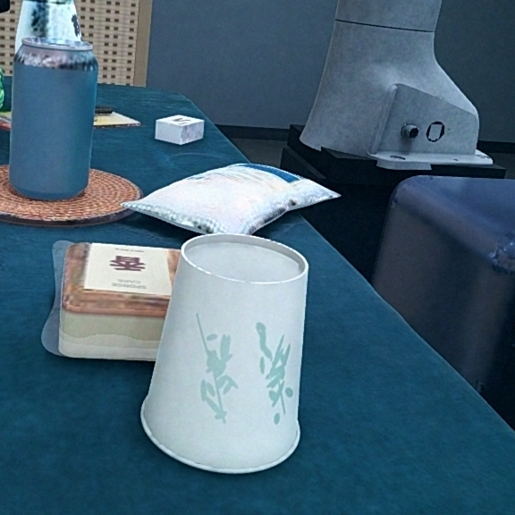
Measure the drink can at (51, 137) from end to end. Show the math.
Actual size ≈ 12.9 cm
Edges: (48, 200), (56, 38)
Apparent size = sqrt((56 - 48)^2 + (200 - 38)^2) = 162 px
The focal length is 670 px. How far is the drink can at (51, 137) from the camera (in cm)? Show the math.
Depth = focal length * actual size / apparent size = 670 * 12.9 / 162 = 53.4 cm
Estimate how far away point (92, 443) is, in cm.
28.1
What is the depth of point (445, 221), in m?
0.59
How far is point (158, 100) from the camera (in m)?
1.08
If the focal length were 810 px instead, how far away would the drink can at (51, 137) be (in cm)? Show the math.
Depth = focal length * actual size / apparent size = 810 * 12.9 / 162 = 64.5 cm
